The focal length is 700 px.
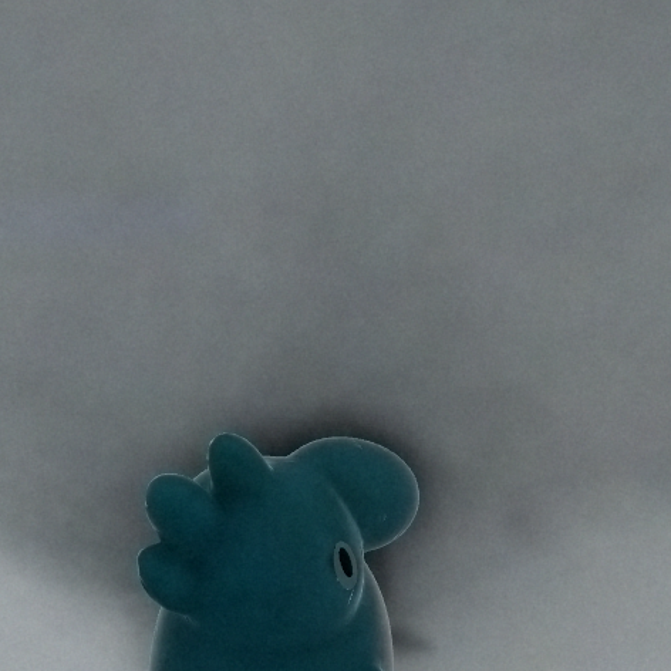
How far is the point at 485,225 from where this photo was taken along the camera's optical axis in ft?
0.421

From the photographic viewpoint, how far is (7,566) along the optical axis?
13.7 cm

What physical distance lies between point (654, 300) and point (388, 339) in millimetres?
50

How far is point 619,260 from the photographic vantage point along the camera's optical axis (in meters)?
0.133

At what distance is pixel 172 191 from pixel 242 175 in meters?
0.012

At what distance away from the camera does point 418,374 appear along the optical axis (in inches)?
5.32

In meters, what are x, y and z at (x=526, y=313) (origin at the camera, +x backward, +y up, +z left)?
(-0.134, 0.004, -0.035)

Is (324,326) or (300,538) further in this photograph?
(324,326)

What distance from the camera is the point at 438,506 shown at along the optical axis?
14.4 centimetres

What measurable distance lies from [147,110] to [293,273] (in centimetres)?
3.7

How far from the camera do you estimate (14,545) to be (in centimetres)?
13.6

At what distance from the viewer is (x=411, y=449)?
0.458 ft

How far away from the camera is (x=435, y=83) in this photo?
12.1cm

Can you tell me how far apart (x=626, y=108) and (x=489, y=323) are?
0.137 ft

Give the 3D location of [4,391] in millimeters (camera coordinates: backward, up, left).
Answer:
(-127, -11, 63)

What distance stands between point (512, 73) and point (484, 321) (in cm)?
4.2

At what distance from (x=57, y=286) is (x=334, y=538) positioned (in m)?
0.066

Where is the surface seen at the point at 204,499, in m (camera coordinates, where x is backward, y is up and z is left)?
(-0.103, -0.025, 0.020)

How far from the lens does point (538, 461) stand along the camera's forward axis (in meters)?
0.143
